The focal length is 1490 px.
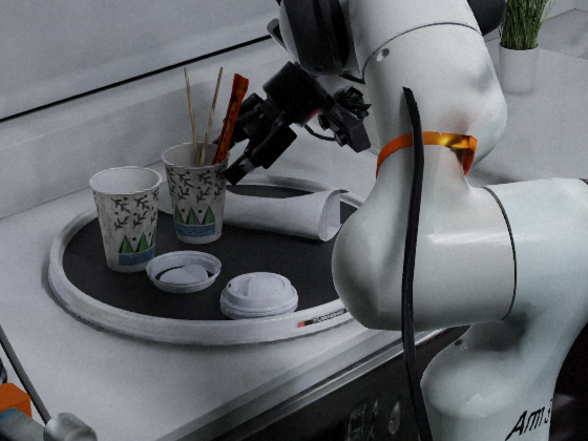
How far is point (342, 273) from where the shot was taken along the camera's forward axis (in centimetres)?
116.7

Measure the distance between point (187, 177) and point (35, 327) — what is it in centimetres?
27.3

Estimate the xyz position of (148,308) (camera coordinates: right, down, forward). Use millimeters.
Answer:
(-172, 104, 1762)

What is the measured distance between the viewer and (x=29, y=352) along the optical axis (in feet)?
5.604

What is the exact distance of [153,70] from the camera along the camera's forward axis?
2.294 m

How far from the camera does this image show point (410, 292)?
1091mm

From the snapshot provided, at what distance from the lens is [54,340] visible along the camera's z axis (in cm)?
173.3

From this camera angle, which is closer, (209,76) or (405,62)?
(405,62)

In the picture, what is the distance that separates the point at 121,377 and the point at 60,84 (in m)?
0.657

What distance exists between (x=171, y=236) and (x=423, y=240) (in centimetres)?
84.1

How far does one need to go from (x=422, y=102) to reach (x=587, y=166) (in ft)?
3.381

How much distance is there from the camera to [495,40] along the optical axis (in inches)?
109.33

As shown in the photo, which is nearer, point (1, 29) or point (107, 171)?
point (107, 171)

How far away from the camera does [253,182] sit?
209.9 centimetres

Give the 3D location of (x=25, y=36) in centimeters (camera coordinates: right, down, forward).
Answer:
(-38.1, -26.2, 210.5)

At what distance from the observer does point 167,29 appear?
7.529 ft

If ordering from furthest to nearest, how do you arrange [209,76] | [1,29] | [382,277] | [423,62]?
[209,76] > [1,29] > [423,62] > [382,277]
